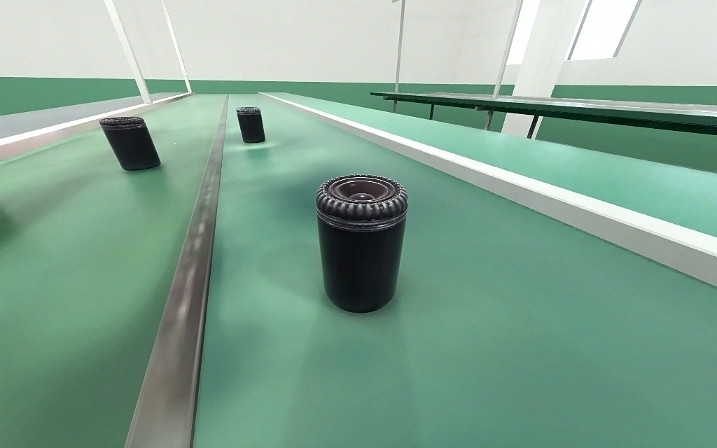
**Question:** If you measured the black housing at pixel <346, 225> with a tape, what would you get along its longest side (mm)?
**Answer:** I make the black housing at pixel <346, 225> about 100 millimetres.

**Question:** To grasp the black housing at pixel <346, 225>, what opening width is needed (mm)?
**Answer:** Best guess: 56 millimetres.

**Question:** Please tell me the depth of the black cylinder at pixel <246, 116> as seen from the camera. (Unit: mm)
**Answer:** Estimated at 628 millimetres.

